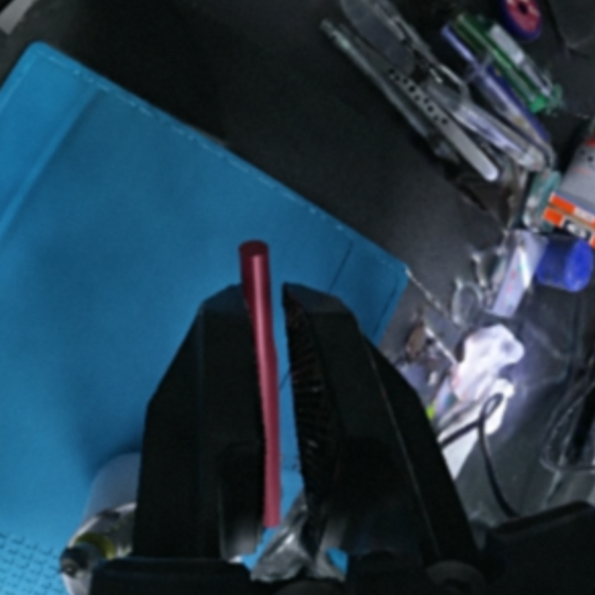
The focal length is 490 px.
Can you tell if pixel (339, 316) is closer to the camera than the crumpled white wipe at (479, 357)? yes
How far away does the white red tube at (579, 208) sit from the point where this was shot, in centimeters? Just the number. 31.0
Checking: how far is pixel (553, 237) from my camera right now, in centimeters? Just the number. 33.3
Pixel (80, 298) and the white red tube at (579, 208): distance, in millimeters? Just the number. 323
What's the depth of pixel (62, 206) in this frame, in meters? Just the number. 0.197
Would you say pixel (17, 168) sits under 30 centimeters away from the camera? yes
